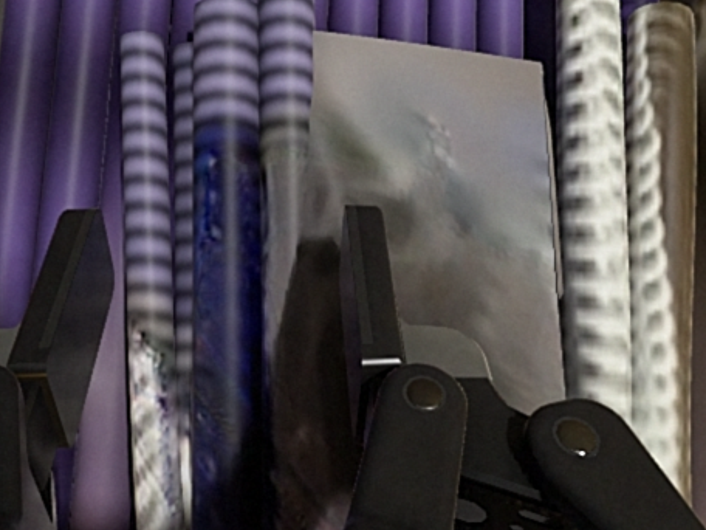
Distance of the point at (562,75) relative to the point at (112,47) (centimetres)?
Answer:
12.0 cm.
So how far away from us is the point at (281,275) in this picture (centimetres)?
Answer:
15.7 cm.
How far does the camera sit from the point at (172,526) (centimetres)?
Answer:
16.0 cm.
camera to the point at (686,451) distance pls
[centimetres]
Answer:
18.5 cm.
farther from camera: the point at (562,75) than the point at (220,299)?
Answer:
Yep.
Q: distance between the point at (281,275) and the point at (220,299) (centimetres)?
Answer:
1.4 cm.
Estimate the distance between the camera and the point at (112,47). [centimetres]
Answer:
17.6 cm.
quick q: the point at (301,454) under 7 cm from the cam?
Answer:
Nope.
